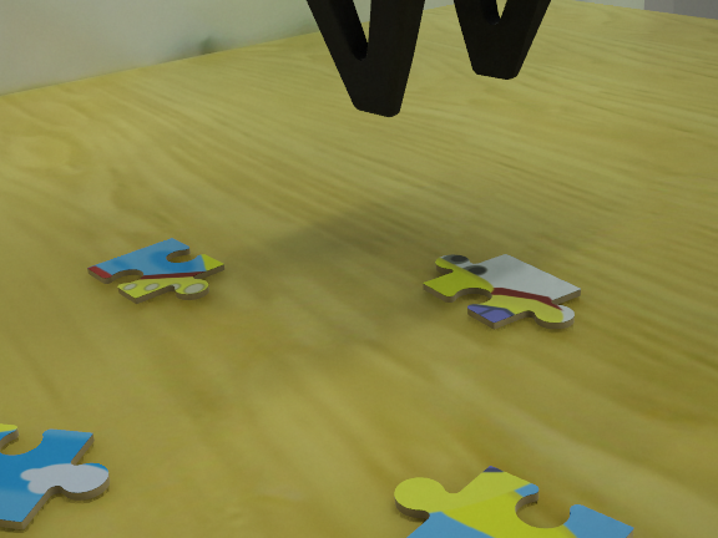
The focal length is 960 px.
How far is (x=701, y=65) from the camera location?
1.539 feet

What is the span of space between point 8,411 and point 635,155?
0.792ft

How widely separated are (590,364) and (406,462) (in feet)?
0.186

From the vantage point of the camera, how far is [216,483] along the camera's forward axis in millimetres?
193

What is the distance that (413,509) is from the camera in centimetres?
18.0

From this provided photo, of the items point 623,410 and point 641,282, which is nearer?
point 623,410

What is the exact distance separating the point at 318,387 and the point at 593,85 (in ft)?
0.913

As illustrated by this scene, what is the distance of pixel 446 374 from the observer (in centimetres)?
22.7

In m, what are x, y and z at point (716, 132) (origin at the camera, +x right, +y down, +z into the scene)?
(0.137, -0.053, 0.376)

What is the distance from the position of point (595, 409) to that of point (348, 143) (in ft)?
0.682

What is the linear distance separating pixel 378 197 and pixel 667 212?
9.5 centimetres

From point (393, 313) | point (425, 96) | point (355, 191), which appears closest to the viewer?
point (393, 313)

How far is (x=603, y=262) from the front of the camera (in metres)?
0.277

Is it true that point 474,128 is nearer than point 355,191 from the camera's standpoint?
No

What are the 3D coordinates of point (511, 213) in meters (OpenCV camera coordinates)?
(0.050, -0.018, 0.314)

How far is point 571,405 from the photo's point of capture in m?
0.212

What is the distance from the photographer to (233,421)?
0.701 ft

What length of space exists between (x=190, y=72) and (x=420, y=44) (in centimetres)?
13.4

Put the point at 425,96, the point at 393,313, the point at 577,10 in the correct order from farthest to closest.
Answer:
the point at 577,10 > the point at 425,96 > the point at 393,313

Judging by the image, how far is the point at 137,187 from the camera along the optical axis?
0.361 m

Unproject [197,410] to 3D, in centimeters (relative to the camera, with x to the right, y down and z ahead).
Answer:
(-3.7, 3.3, 21.9)

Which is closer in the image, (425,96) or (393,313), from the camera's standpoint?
(393,313)

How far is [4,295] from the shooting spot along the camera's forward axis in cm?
28.1
